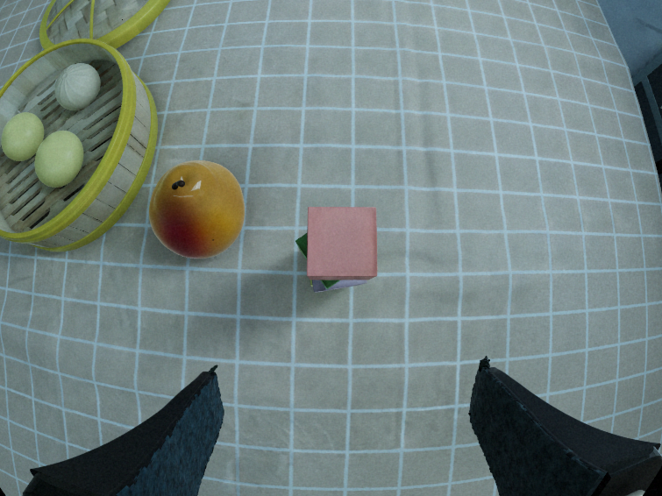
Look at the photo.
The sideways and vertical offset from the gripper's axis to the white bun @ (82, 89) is 25.2cm left and 13.8cm up.
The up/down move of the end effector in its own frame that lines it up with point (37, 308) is 7.8cm down.
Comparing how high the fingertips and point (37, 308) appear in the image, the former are lower.
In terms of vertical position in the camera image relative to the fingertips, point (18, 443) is further down.
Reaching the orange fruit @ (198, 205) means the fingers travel 9.7cm left, 3.5cm up and 14.1cm forward.
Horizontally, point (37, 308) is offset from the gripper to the left.
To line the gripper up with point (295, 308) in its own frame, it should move 3.5cm left and 6.2cm down.
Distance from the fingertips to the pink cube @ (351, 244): 7.8cm.
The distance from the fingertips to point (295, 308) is 19.3cm.
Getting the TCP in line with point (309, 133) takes 2.6cm left and 7.9cm up.
